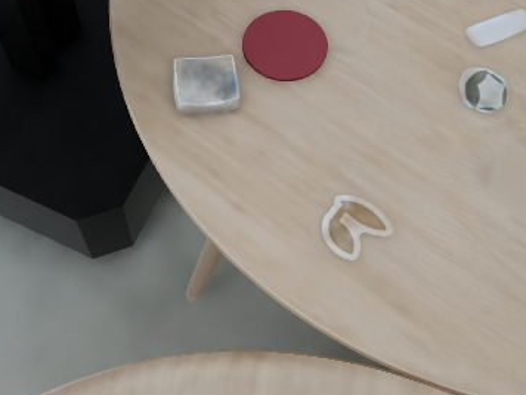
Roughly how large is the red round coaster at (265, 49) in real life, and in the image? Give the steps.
True span ≈ 9.0 cm
Opposite edges: (242, 45), (328, 45)
Span in pixels = 328 - 242 = 86 px
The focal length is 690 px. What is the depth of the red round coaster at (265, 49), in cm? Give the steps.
Distance from the camera = focal length × true span / span in pixels = 690 × 9.0 / 86 = 72.2 cm
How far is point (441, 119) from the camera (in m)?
0.69
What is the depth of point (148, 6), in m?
0.76
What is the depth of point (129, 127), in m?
1.31
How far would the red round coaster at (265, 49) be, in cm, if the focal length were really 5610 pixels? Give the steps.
Distance from the camera = focal length × true span / span in pixels = 5610 × 9.0 / 86 = 587.1 cm
